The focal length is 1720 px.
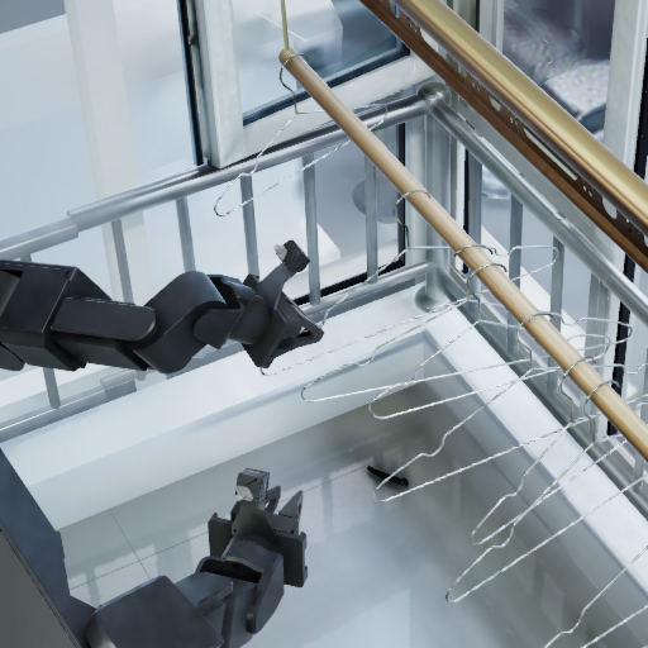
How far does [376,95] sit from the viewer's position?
2938 millimetres

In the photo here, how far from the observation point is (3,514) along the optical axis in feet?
4.604

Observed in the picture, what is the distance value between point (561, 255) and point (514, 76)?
1152 millimetres

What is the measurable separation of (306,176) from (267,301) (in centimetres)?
107.2

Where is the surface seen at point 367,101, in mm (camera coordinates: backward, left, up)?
(-2933, -75, 380)

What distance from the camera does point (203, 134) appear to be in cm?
281.5

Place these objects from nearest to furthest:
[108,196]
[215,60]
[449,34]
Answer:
[449,34], [215,60], [108,196]

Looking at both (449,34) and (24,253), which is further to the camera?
(24,253)

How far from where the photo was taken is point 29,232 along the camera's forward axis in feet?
9.130

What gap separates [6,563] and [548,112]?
0.658m

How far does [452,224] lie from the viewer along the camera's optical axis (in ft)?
6.402

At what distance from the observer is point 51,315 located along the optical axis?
6.437ft

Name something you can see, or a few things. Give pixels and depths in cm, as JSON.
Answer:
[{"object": "tan hanging rod", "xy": [372, 153], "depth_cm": 206.0}, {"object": "metal balcony railing", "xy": [442, 125], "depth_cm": 305.6}, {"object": "overhead drying rack bar", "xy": [490, 76], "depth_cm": 168.8}]

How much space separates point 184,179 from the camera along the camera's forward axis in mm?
2867

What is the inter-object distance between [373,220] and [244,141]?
39.3 centimetres

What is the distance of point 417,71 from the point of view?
9.721 feet

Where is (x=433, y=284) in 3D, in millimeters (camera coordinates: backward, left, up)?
(-3307, -211, 77)

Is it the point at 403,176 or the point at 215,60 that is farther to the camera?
the point at 215,60
